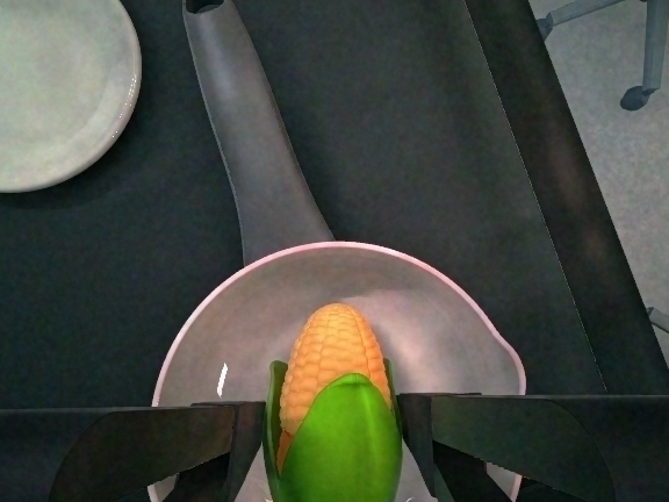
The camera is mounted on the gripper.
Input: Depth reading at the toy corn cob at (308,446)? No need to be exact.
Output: 8 centimetres
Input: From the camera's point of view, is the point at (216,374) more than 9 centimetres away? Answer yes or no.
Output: Yes
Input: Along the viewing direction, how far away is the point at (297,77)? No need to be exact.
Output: 13 centimetres
